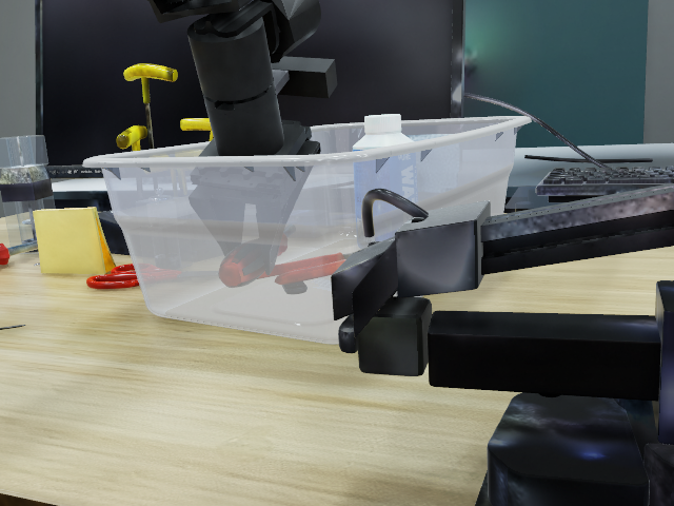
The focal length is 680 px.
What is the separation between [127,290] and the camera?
0.681 metres

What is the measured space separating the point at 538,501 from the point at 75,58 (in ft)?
3.520

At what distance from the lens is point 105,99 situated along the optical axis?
1089mm

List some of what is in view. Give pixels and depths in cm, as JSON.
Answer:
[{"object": "red handled scissors", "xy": [117, 278], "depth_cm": 70.9}, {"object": "yellow handled hex key", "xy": [126, 136], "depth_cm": 81.6}]

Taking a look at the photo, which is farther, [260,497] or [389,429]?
[389,429]

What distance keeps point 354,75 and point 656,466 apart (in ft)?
2.461

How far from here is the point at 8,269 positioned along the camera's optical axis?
810 millimetres

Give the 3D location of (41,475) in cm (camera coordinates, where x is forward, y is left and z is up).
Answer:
(34.2, 14.9, -11.2)

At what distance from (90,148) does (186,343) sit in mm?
695

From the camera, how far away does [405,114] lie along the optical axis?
894mm

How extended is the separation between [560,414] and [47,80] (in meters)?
1.078

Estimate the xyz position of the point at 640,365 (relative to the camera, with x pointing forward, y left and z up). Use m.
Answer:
(0.256, -0.115, -0.042)

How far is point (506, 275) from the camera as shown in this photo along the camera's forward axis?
0.643 metres

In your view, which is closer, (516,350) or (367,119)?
(516,350)

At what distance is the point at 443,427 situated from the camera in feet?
1.192

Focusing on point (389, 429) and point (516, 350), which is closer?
point (516, 350)

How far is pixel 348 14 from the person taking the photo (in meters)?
0.922

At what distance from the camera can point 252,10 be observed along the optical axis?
0.509 metres
